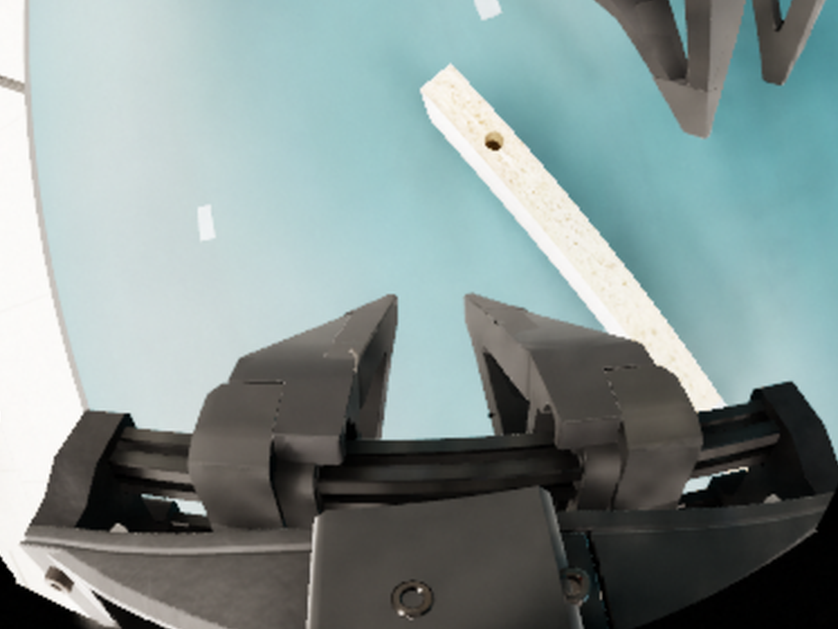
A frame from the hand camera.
Before approaching the wooden board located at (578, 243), the arm must first move 5.8 cm to the right and 0.3 cm up.
Distance from the claw tips to point (452, 102) is estimated at 8.1 cm.
In this image, the depth of the wooden board is roughly 19.3 cm.
Only counting the approach direction, point (436, 39) is forward of the fingertip plane by 13.5 cm.
